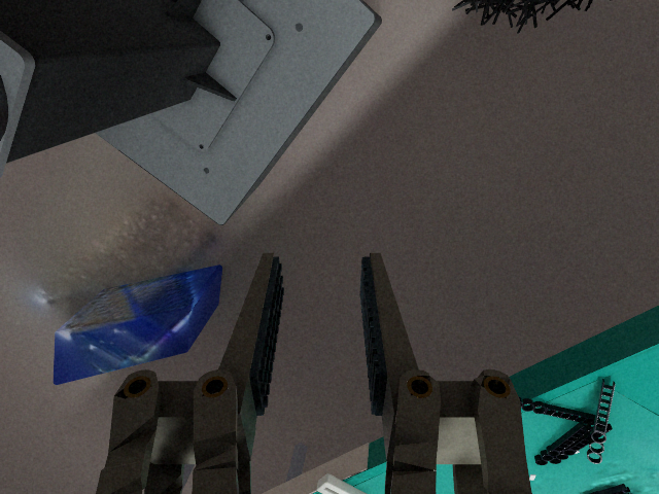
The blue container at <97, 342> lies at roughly one hundred eighteen centimetres from the camera.
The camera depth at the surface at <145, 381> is nine centimetres.
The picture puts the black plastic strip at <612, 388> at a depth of twenty-eight centimetres.
